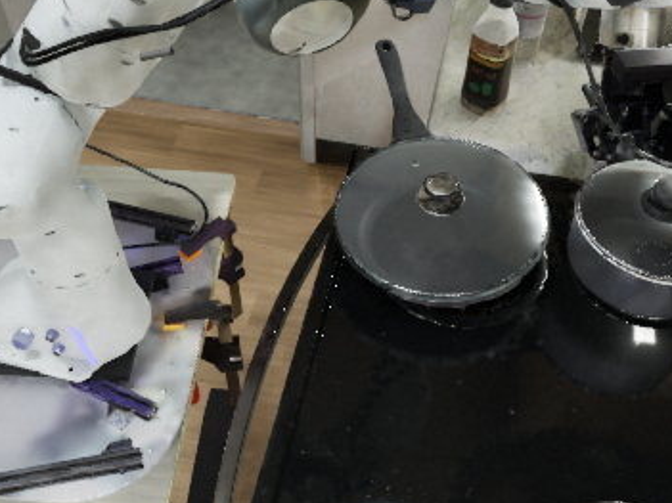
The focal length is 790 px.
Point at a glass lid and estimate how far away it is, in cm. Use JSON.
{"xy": [416, 228], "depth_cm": 95.5}
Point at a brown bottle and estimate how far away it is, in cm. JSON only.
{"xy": [485, 39], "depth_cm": 120.4}
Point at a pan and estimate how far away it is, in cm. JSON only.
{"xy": [406, 129], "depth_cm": 110.1}
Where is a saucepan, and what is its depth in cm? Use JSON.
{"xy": [609, 285], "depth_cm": 90.6}
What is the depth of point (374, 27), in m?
2.07
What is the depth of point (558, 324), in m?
0.97
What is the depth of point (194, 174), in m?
1.27
